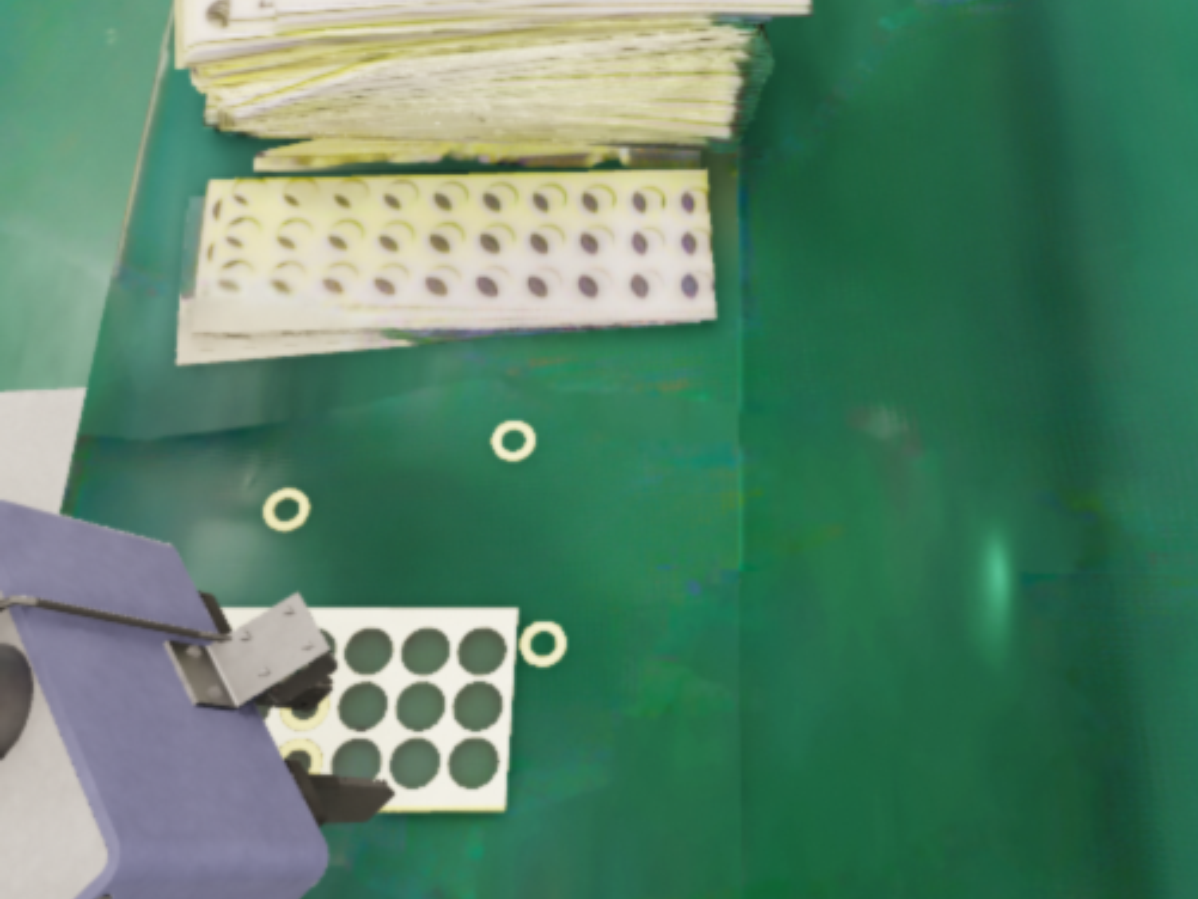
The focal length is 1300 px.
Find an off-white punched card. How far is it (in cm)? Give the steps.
Pixel: (441, 249)
Edges: (200, 257), (712, 242)
Size in the image = √((712 − 200)² + (257 − 242)²) = 512 px
Physical size ≈ 29.4 cm
Distance = focal length × physical size / size in the image = 1300 × 29.4 / 512 = 74.6 cm
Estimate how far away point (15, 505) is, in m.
0.426
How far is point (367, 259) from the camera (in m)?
0.753
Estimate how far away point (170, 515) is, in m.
0.692
